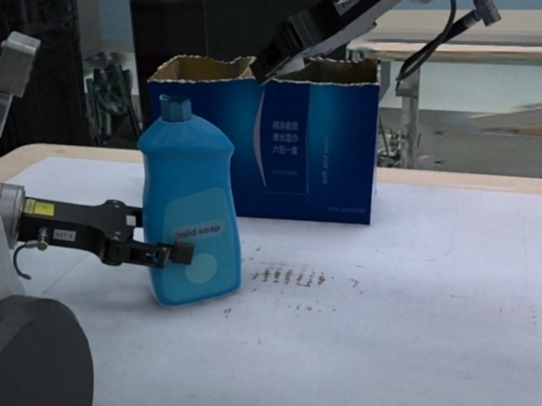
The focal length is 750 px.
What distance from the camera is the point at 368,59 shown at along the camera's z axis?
861 millimetres

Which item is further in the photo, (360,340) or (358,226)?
(358,226)

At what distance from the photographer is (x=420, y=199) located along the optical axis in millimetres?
910

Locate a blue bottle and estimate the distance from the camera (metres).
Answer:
[202,152], 0.644 metres

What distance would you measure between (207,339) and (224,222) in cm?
10.6

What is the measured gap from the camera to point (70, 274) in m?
0.762

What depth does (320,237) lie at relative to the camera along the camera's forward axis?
821mm

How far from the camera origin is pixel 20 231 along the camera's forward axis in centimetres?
63.9

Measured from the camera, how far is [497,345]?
0.623 metres

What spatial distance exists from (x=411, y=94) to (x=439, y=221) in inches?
55.76

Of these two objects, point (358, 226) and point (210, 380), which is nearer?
point (210, 380)

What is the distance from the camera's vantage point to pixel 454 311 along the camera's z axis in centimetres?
67.4

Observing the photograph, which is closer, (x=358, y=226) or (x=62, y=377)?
(x=62, y=377)

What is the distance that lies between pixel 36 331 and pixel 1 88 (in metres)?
0.333

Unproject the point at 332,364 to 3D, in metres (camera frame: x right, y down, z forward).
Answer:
(0.049, 0.130, 0.607)

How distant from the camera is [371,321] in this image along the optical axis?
2.175 feet

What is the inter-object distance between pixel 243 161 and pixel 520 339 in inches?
14.24

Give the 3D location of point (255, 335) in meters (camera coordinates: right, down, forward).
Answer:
(-0.014, 0.115, 0.648)
